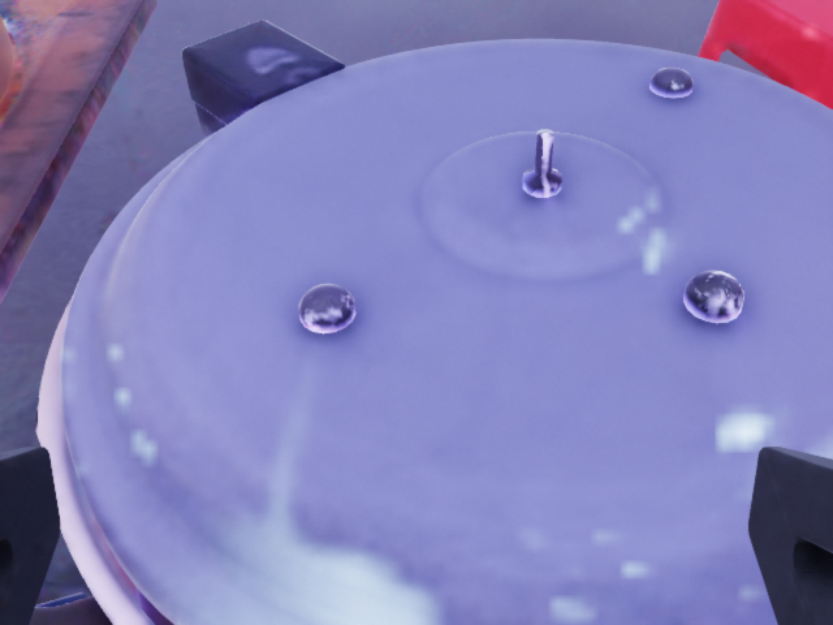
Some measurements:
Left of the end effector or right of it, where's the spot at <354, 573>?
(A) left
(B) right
A
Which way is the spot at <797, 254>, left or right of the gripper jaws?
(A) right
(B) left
A
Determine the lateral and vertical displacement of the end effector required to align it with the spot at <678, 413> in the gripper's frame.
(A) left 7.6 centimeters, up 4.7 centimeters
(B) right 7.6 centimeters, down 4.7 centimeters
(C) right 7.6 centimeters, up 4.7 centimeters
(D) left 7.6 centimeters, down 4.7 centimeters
B
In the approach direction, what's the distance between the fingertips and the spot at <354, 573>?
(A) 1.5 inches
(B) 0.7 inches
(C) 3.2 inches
C
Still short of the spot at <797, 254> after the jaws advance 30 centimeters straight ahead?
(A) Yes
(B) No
B
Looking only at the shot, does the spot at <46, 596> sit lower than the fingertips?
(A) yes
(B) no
A
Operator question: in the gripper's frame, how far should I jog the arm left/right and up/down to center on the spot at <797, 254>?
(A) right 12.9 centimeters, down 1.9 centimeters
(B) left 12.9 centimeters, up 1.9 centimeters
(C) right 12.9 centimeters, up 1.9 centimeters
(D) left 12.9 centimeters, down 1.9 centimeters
A
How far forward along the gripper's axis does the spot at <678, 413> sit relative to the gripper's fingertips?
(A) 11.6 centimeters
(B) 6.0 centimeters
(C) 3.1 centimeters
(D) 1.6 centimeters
A
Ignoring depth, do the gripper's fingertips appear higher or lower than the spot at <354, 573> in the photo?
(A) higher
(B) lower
A
